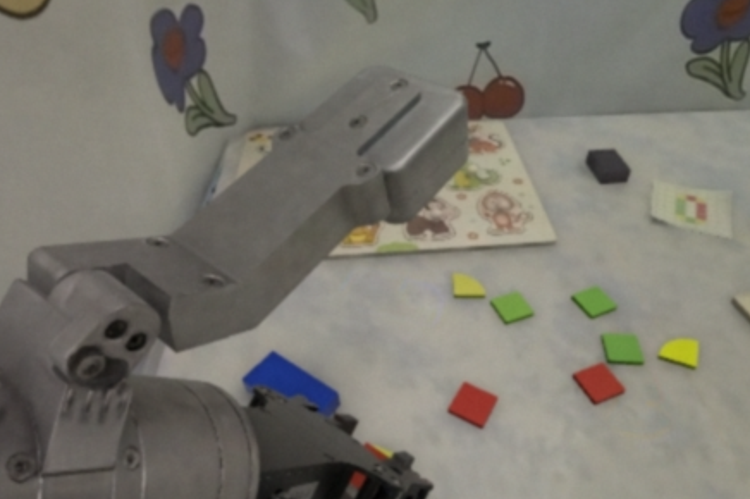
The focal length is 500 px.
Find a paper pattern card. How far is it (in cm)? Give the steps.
Pixel: (675, 210)
Opposite edges: (652, 202), (730, 215)
Span in the image = √((730 − 652)² + (215 − 202)²) = 79 px
True span ≈ 7.3 cm
Distance = focal length × true span ÷ span in the image = 500 × 7.3 ÷ 79 = 46.2 cm
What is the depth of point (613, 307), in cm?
39.9
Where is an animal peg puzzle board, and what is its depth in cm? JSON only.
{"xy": [513, 171], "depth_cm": 53.0}
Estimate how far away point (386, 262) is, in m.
0.44
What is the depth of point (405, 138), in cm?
14.7
